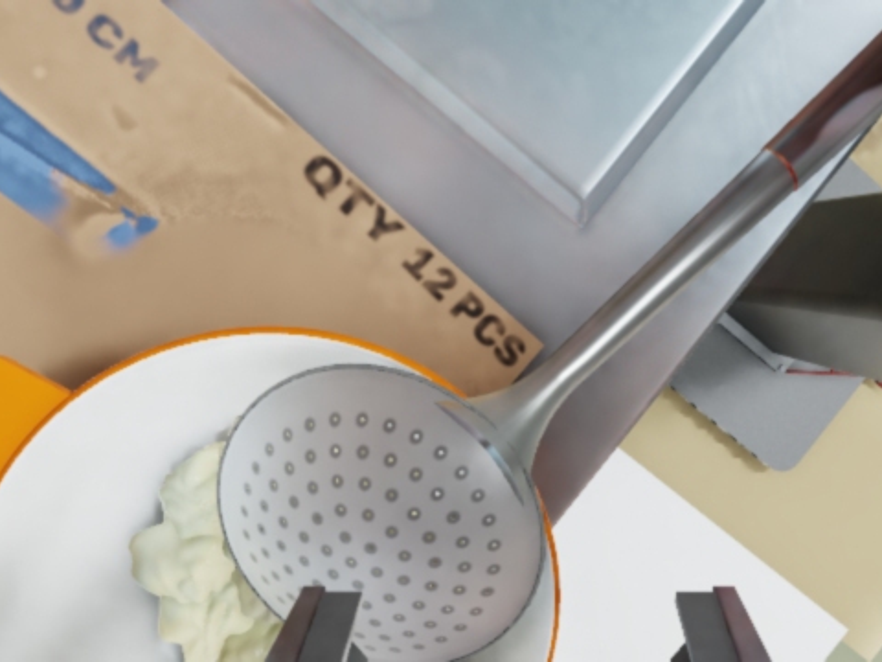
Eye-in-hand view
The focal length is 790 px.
The approach depth from the fingertips to the steel slotted skimmer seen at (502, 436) is about 0.104 m.
The horizontal and vertical correction to target the pale lumpy food seen at (208, 618) is 0.124 m to the left and 0.102 m down.
Relative to where the gripper currently aims, pixel (445, 19) lies 0.031 m to the left and 0.122 m up.
The forward offset of the pale lumpy food seen at (208, 618) from the gripper's fingertips along the approach axis is 0.119 m.
The left/right gap between the gripper fingers and the steel slotted skimmer measures 0.007 m to the left.
